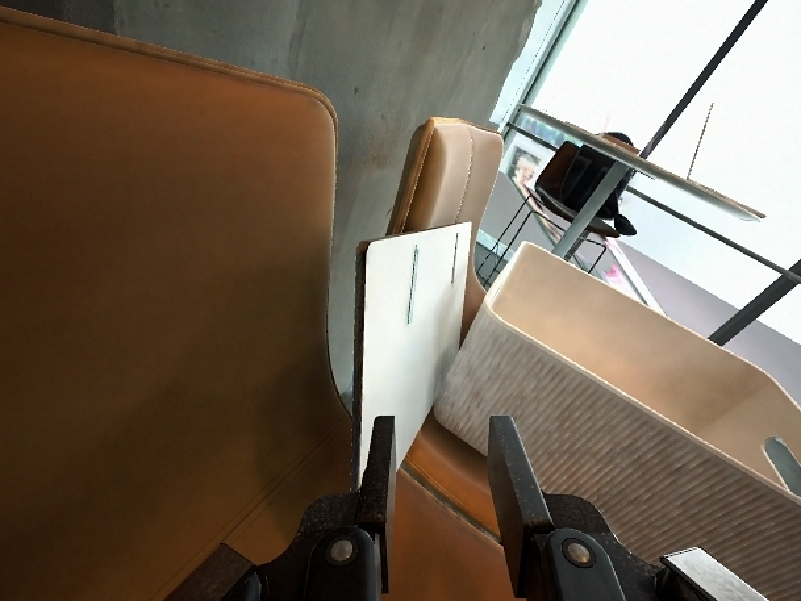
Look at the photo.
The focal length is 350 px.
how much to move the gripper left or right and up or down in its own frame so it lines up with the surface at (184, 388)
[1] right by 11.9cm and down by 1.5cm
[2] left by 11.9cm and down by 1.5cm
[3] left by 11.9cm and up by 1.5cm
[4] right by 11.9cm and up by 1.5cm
[2]
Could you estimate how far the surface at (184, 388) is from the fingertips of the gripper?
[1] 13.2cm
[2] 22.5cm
[1]
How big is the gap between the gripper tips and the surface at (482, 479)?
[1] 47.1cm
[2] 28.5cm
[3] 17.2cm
[2]
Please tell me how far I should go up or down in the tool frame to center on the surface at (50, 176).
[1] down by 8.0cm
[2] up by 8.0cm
[2]
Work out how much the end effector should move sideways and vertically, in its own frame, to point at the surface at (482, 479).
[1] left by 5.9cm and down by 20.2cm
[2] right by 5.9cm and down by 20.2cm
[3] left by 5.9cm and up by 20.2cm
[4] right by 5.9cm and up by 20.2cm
[2]
